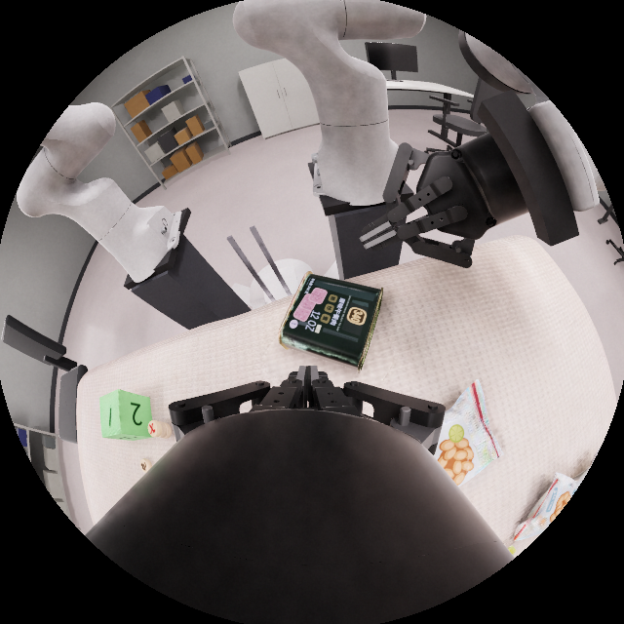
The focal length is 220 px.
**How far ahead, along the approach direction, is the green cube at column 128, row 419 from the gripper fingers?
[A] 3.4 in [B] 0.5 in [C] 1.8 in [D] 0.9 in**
C

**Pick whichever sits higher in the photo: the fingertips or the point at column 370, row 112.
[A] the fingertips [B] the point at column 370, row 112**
B

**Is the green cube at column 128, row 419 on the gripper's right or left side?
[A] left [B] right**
A

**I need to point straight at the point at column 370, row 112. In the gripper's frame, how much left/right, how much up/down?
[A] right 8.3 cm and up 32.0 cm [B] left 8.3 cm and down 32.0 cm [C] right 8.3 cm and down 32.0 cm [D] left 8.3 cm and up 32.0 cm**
A

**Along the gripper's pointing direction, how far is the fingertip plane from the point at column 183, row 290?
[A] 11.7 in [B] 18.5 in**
A

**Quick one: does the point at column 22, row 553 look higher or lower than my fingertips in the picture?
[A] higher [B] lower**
B

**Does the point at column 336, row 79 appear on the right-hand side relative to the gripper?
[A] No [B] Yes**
B

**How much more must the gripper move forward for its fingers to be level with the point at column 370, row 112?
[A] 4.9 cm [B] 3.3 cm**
A

